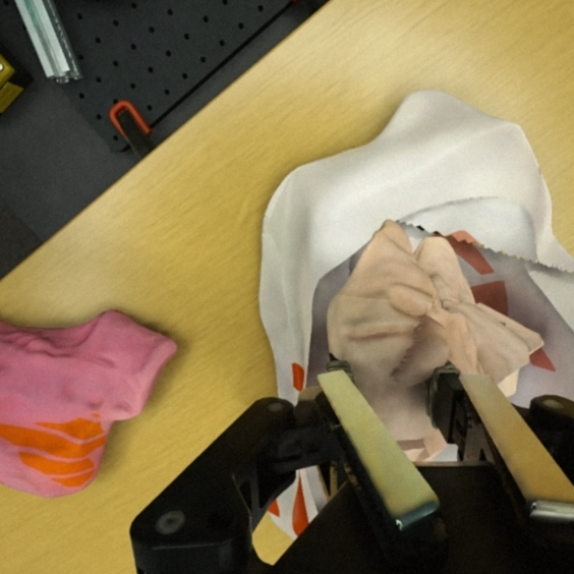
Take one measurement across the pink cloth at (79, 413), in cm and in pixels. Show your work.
Real span ≈ 15.3 cm
Edge pixels: (79, 324), (79, 490)
Apparent span = 490 − 324 = 166 px
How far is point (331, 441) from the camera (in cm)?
10.3
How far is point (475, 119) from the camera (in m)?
0.243
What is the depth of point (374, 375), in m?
0.152
